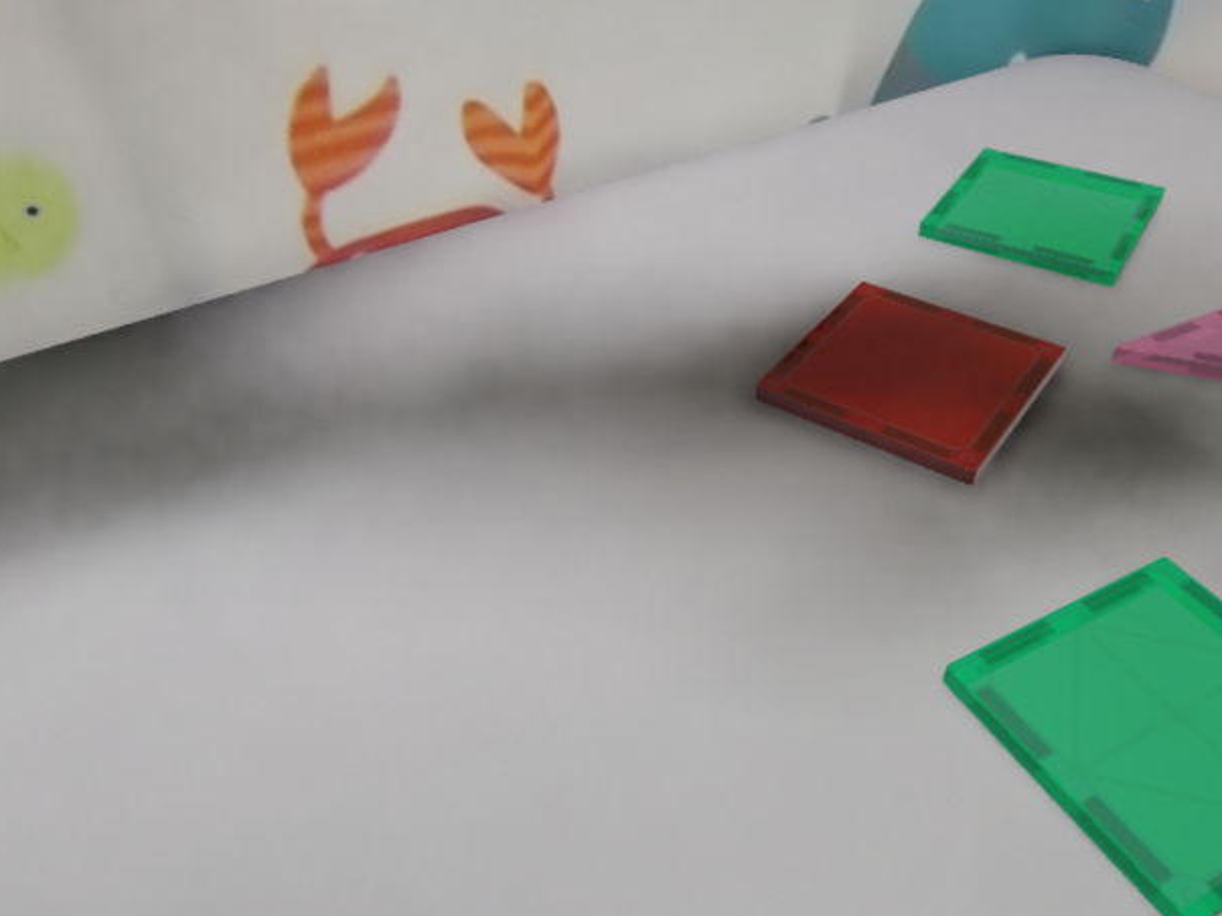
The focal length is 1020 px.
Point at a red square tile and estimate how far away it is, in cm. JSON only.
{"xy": [888, 377], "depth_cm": 32.7}
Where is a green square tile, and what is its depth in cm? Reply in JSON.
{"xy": [1194, 765], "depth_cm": 22.7}
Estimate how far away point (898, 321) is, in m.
0.35
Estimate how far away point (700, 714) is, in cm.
24.6
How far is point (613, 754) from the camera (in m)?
0.24
